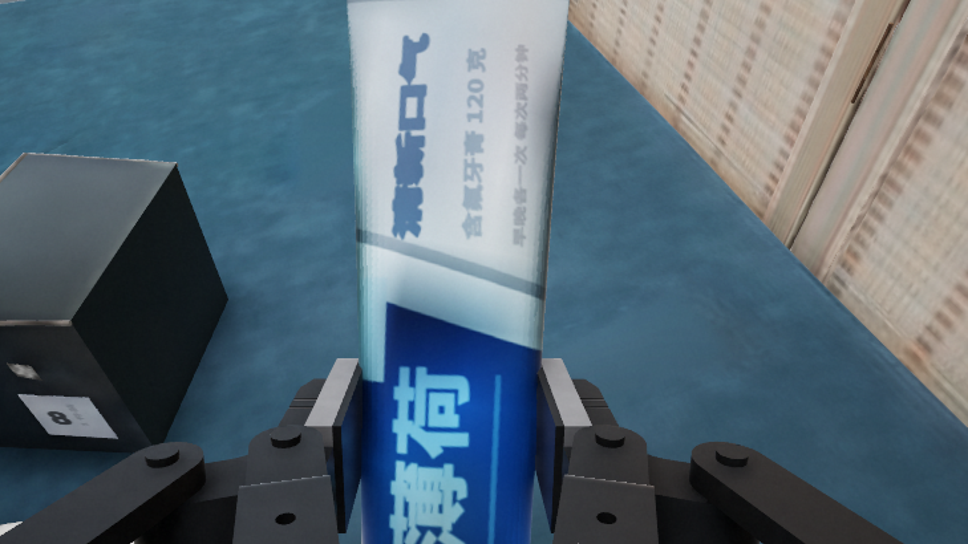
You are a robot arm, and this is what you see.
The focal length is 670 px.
Left of the end effector or right of it, where's the box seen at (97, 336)?
[A] left
[B] right
A
Would the gripper still be short of the box after advancing 6.8 centimeters in the direction it points?
[A] Yes
[B] No
A
